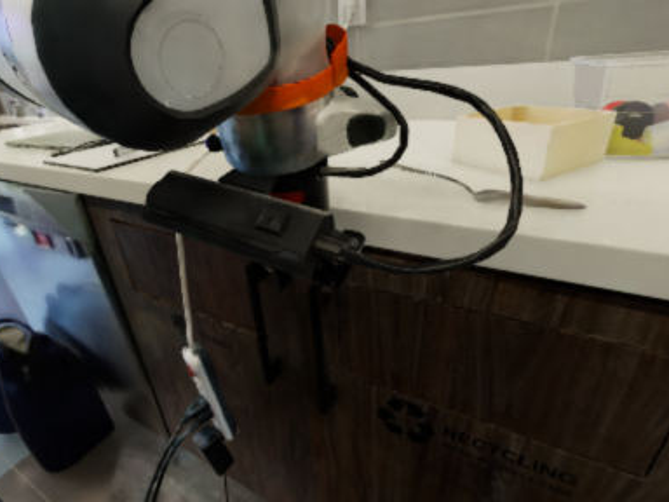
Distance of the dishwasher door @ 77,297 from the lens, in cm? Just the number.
84.8

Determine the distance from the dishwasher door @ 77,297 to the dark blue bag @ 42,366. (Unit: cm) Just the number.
24.4

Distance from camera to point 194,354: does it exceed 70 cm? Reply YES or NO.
NO

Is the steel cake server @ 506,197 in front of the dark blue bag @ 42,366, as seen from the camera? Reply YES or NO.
YES

